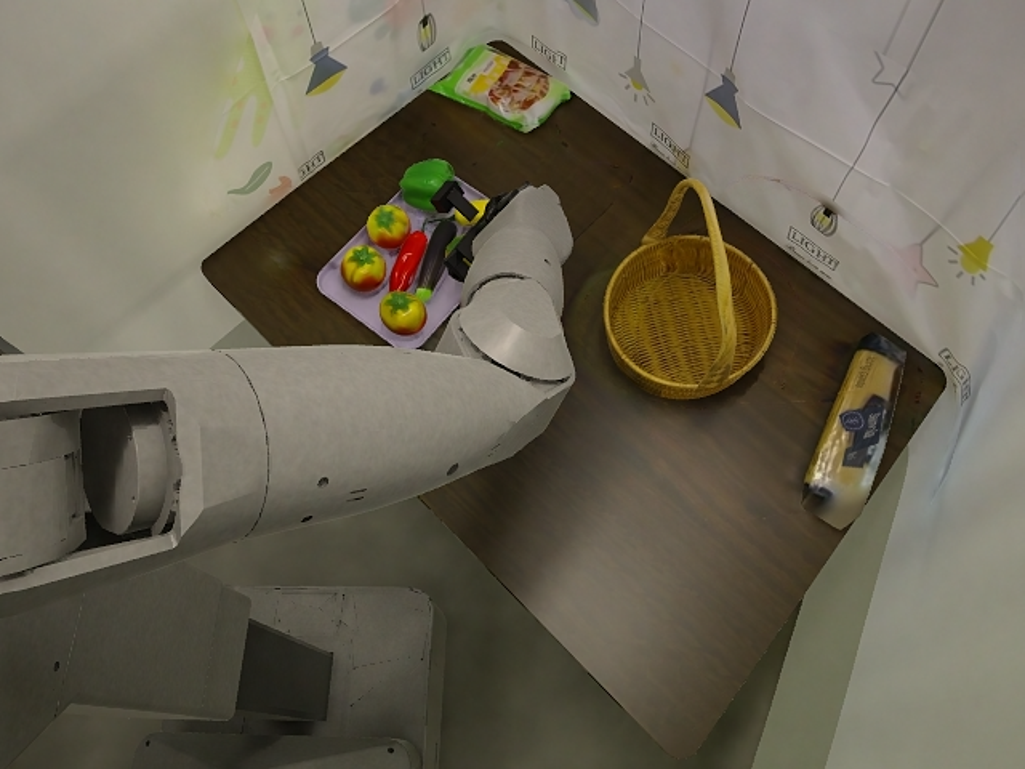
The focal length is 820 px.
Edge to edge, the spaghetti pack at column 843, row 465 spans 0.08 metres.
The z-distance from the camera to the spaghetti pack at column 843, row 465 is 1.14 metres.
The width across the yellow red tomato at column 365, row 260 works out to 0.07 metres.
